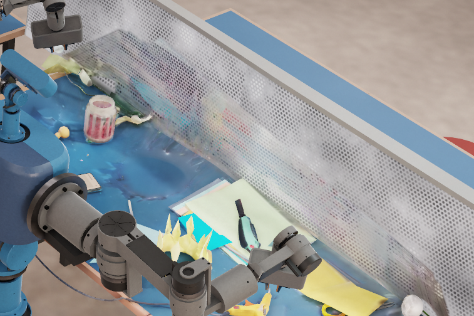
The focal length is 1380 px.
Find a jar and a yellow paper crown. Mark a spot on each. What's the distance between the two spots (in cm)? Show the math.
Jar: pixel (99, 121), depth ~ 391.4 cm
Yellow paper crown: pixel (182, 244), depth ~ 360.6 cm
Difference in the image plane ~ 41.6 cm
Depth difference = 391.4 - 360.6 = 30.8 cm
Total distance = sqrt(difference in the image plane**2 + depth difference**2) = sqrt(41.6**2 + 30.8**2) = 51.8 cm
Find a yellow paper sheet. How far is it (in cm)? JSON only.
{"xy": [339, 292], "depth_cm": 354.5}
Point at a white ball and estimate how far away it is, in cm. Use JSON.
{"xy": [410, 303], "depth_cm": 349.1}
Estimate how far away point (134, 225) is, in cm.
295.7
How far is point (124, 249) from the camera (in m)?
2.927
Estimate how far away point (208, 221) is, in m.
3.724
